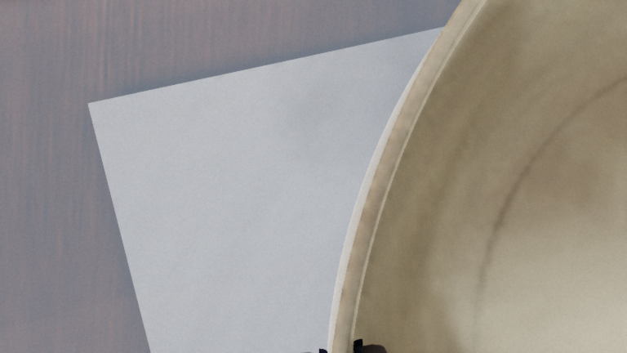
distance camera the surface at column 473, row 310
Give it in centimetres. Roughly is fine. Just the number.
14

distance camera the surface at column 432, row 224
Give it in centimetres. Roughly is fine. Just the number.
14

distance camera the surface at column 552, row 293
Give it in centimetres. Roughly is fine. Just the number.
15

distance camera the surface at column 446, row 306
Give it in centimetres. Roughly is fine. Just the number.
14

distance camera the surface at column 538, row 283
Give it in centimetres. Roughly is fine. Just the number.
15

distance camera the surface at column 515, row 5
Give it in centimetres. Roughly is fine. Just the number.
13

